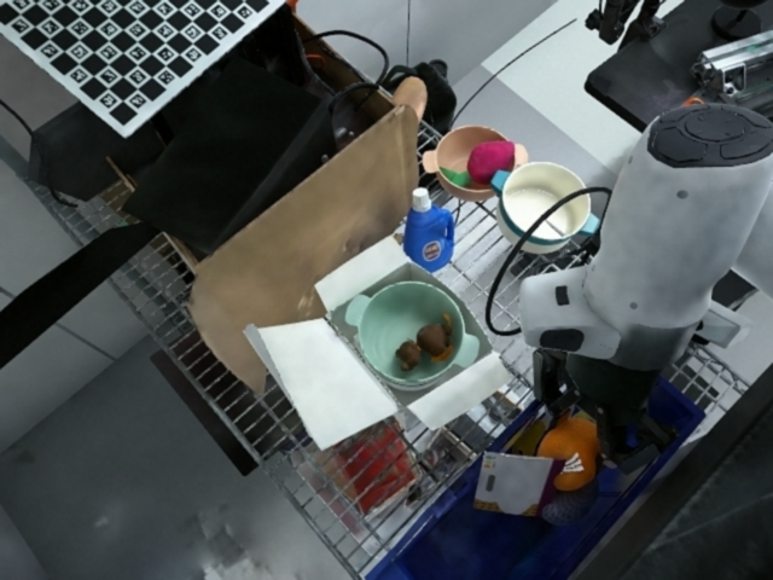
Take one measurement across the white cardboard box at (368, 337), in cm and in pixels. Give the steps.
True size ≈ 19.0 cm
Opposite edges: (328, 275), (421, 421)
Apparent size = √((421 − 328)² + (421 − 275)²) = 173 px
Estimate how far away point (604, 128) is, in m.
1.800
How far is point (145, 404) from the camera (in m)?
1.454
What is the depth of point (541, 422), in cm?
68.6
